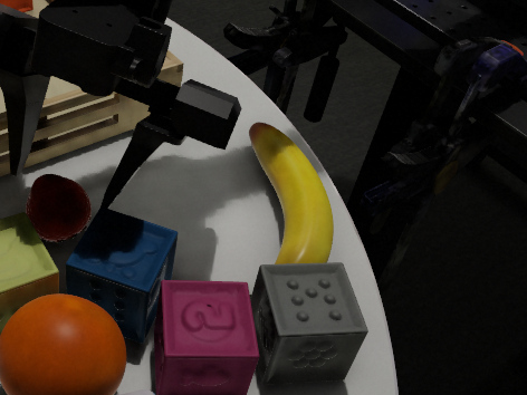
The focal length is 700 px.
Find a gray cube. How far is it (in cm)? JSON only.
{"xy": [314, 300], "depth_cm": 42.5}
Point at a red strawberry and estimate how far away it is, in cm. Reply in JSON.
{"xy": [72, 209], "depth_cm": 47.5}
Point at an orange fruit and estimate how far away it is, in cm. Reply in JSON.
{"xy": [72, 346], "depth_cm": 36.4}
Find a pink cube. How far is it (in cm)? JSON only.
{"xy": [211, 355], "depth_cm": 38.5}
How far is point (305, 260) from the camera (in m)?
0.472
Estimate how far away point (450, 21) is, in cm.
71.1
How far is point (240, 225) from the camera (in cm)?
53.4
